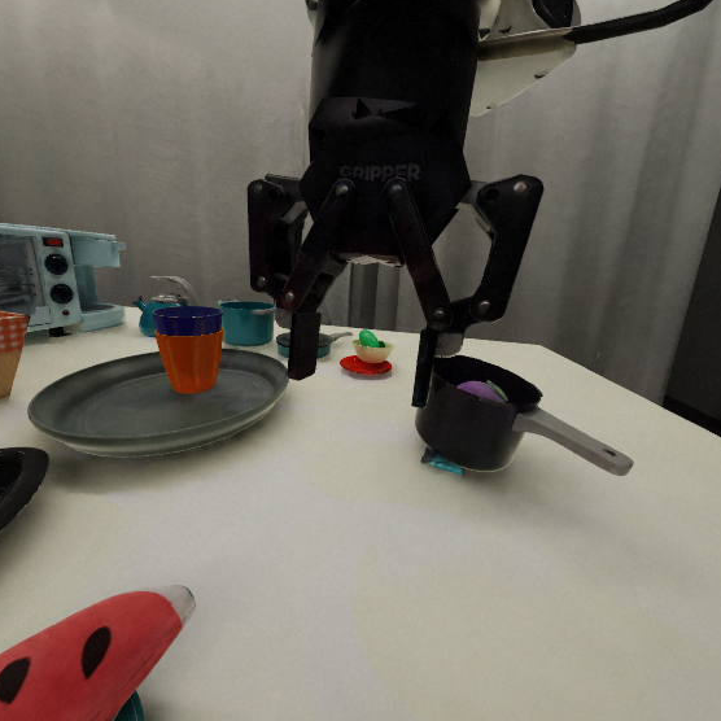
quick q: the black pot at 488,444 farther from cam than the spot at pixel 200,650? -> Yes
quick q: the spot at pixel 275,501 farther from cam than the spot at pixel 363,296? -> No
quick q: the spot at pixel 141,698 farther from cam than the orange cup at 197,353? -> No
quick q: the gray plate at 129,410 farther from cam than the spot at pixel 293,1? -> No
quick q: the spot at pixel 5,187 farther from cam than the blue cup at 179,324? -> Yes
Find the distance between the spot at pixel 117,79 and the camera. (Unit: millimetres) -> Around 1062 mm
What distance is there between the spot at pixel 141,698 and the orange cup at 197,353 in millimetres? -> Around 296 mm
